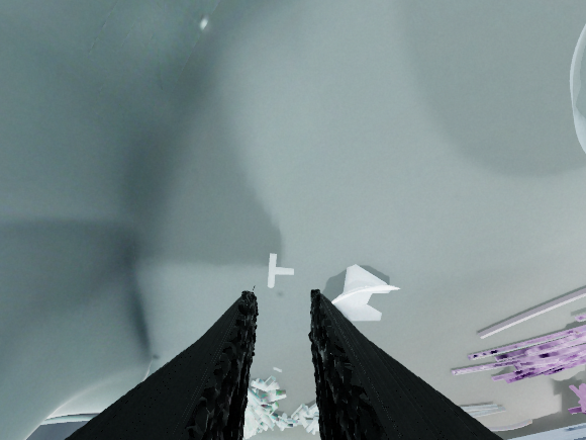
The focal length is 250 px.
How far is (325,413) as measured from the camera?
65 mm

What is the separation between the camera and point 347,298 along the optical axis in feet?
0.41

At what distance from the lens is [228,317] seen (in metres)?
0.07

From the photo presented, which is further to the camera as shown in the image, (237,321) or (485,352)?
(485,352)

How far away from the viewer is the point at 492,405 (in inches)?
7.23

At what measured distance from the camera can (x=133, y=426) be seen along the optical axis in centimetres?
3.3

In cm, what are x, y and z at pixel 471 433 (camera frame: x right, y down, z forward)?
(2.5, 3.1, 3.3)

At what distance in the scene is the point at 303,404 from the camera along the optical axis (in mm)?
172

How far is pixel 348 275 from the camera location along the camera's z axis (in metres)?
0.12

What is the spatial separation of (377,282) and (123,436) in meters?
0.10

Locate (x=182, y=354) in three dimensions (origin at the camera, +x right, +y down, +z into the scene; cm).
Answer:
(-2.3, 3.0, 5.0)

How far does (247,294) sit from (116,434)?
1.98 inches

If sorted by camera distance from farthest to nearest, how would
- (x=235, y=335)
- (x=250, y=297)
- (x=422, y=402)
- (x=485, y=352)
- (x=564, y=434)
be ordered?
(x=564, y=434) > (x=485, y=352) > (x=250, y=297) > (x=235, y=335) > (x=422, y=402)

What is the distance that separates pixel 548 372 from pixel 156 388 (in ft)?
0.77

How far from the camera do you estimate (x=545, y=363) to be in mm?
149

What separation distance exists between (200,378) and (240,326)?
0.02 meters

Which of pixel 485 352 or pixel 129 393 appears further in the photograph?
pixel 485 352
